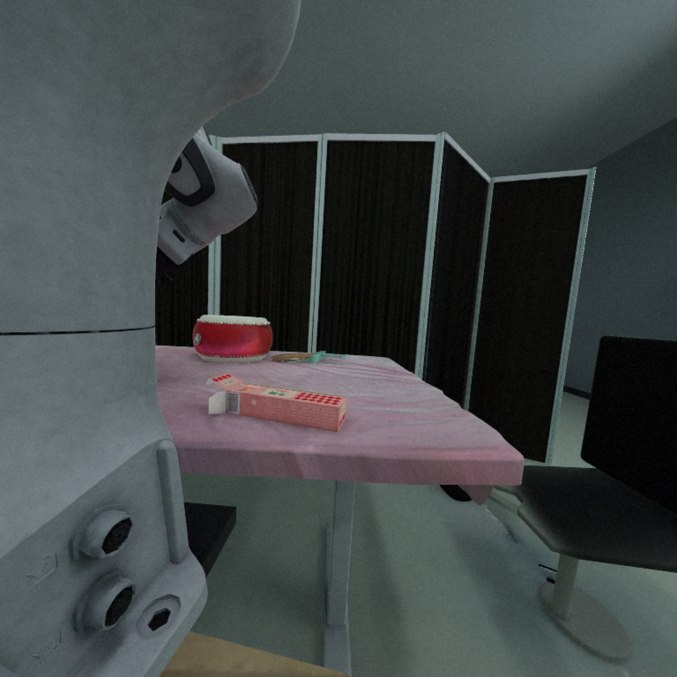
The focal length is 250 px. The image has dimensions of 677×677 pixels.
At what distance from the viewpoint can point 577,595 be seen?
785 mm

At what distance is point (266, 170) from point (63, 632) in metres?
1.570

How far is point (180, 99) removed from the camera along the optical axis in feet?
0.389

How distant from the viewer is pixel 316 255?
1278 mm

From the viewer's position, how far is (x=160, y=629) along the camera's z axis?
111 mm

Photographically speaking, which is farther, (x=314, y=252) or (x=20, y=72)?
(x=314, y=252)

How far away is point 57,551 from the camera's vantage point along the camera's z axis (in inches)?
3.40

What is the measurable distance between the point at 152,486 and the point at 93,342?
7.4 cm

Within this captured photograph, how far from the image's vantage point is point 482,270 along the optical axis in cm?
155.0

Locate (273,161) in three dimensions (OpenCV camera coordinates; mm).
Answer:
(-335, -914, 1273)

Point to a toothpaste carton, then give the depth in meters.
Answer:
(287, 403), 0.350 meters

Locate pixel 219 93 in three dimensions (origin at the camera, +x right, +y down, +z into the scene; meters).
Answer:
(-0.065, -0.134, 0.135)

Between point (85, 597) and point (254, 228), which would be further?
point (254, 228)

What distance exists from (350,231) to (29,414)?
4.315ft

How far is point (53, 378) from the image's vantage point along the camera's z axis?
92 mm

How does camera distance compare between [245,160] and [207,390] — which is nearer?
[207,390]

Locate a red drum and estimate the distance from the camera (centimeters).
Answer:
(210, 331), 69.1 centimeters

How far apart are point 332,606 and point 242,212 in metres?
0.978

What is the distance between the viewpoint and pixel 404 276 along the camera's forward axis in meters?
1.259
